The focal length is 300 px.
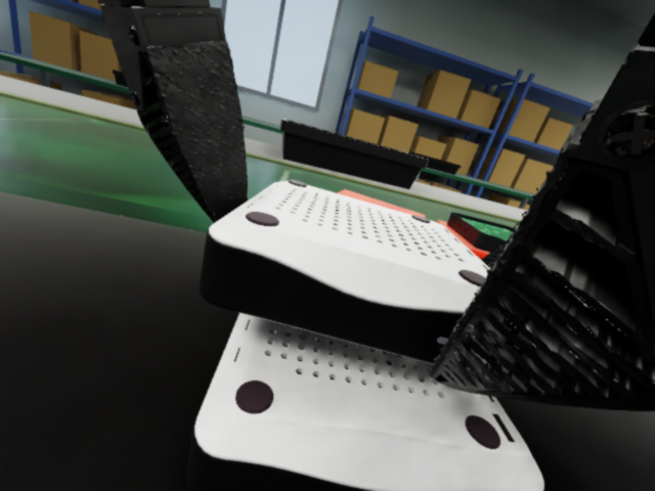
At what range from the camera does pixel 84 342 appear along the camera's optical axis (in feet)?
0.38

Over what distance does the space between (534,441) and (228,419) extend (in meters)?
0.13

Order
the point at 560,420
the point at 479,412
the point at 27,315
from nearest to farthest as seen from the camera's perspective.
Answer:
the point at 479,412 → the point at 27,315 → the point at 560,420

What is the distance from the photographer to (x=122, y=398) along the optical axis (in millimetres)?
100

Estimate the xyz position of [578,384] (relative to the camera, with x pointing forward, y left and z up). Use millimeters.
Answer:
(45, -39, -21)

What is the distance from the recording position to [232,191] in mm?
122

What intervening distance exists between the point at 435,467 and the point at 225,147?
0.405ft

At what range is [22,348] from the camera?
10.8cm

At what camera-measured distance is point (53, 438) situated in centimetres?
8.5

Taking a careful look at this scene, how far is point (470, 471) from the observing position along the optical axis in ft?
0.27

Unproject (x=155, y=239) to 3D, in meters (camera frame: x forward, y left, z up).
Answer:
(0.205, 0.120, 0.004)

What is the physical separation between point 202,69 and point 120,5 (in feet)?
0.08

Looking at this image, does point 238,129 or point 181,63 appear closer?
point 181,63

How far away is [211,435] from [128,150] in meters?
0.48

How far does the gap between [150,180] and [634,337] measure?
38.5 cm

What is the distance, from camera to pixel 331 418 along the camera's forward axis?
8.3 centimetres

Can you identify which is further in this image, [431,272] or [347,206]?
[347,206]

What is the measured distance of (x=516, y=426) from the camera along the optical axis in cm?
13.3

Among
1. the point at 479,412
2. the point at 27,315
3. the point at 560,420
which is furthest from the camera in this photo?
the point at 560,420

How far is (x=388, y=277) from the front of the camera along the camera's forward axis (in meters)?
0.09

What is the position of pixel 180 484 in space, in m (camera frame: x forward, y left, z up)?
(0.083, 0.041, -0.067)

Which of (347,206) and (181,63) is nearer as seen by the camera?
(181,63)

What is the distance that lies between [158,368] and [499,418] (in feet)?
0.41
